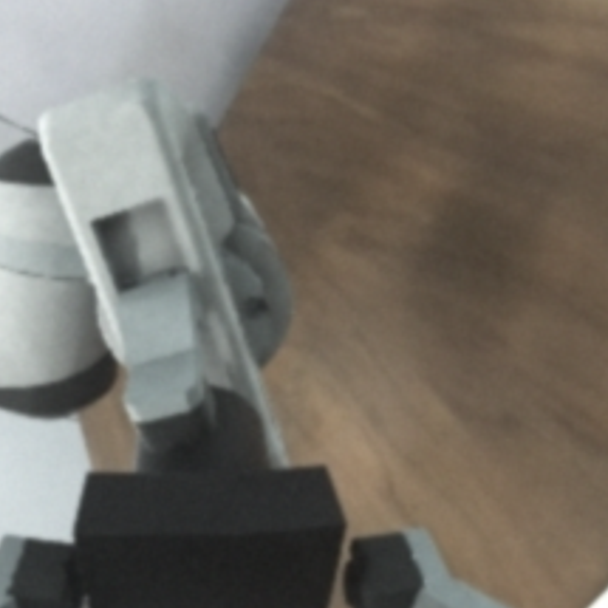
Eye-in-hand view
For point [241, 434] and point [38, 114], which is farther from the camera? Answer in JSON.
Answer:
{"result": "point [38, 114]"}
is point [298, 295] further away than 30 inches from cam
Answer in JSON.
Answer:
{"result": false}
Compared with point [369, 7], is point [188, 394] farther from the camera? Answer in JSON.
Answer:
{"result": false}
Does the gap between the lens and point [258, 120] exceed 49 inches? Answer in JSON.
Answer:
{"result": false}
What's the as-the-crow-flies distance from point [38, 114] to point [298, 295] (inches)? Answer in JSON.
Answer:
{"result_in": 14.7}
Depth reading at point [337, 63] (inches)? Answer in JSON.
Answer:
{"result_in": 20.5}
Point [337, 63] and point [258, 120]: distance (inches)? Answer in JSON.
Answer:
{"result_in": 4.9}
